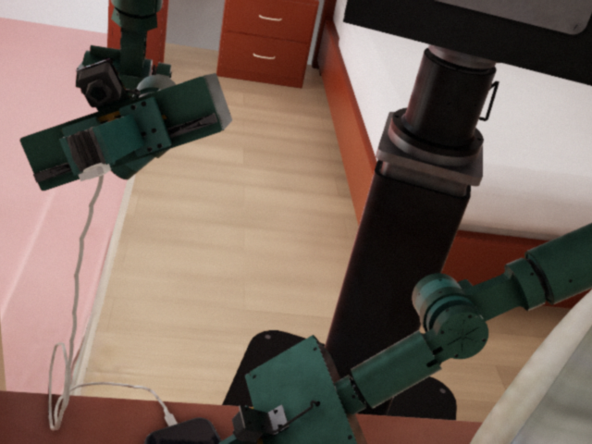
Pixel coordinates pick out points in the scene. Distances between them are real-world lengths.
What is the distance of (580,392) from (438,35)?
523 millimetres

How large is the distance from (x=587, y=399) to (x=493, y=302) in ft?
0.82

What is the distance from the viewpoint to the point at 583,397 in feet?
1.43

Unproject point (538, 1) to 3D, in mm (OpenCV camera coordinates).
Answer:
(281, -255, 783)

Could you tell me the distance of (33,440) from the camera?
2.401 ft

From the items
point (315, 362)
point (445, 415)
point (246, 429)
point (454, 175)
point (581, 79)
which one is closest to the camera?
point (246, 429)

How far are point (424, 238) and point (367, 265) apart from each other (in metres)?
0.10

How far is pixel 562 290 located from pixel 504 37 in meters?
0.33

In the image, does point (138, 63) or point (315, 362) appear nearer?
point (315, 362)

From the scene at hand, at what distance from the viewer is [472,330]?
25.71 inches

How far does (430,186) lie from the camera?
3.147ft

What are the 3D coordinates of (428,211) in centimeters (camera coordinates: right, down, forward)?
(19.0, -1.5, 97.0)

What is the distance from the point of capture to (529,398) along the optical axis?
0.50m

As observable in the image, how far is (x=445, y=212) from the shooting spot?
96.5 cm

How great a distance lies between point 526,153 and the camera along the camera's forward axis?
216.7 cm

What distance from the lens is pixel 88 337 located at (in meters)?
1.92
